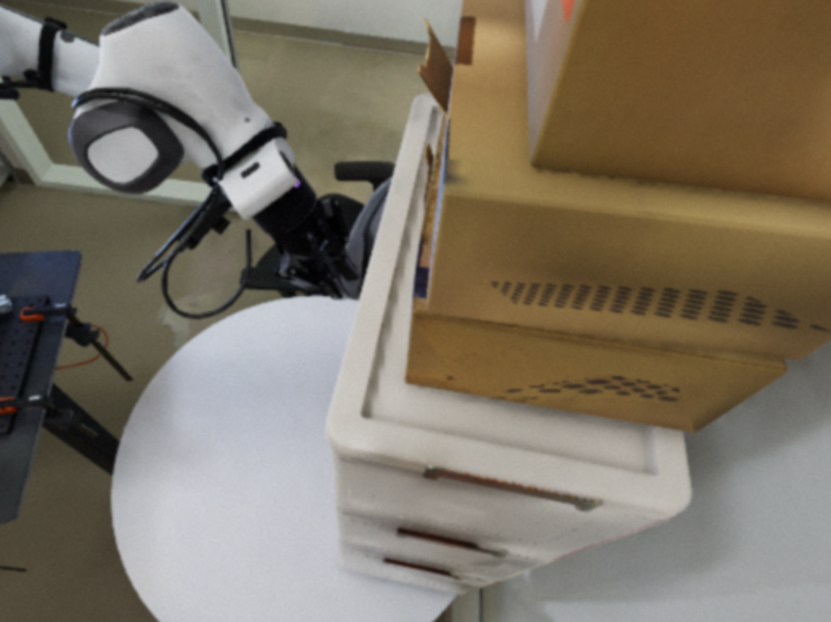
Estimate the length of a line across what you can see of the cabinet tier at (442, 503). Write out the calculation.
True size: about 27.8 cm
Edges: (332, 482), (617, 538)
Size in pixels = sqrt((617 - 332)^2 + (538 - 482)^2) = 290 px
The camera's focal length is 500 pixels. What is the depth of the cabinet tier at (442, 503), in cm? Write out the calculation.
Distance from the camera = focal length * true size / size in pixels = 500 * 27.8 / 290 = 47.9 cm
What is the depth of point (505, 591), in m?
1.036
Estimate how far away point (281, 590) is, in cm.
104.5
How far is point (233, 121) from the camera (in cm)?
46.5
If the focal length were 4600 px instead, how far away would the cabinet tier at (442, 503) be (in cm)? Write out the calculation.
Distance from the camera = focal length * true size / size in pixels = 4600 * 27.8 / 290 = 441.0 cm
